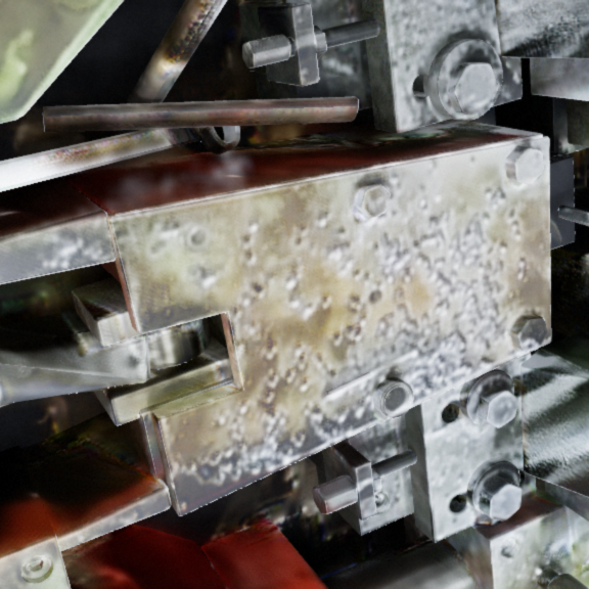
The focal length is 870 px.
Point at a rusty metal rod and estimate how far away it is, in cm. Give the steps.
Pixel: (300, 115)
Edge pixels: (43, 119), (357, 108)
Size in the image = √((357 − 43)² + (119 − 108)²) = 314 px
Actual size ≈ 16.8 cm
Depth = focal length × actual size ÷ size in the image = 870 × 16.8 ÷ 314 = 46.5 cm
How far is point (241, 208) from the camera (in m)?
0.424
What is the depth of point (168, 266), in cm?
41.8
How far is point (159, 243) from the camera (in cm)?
41.2
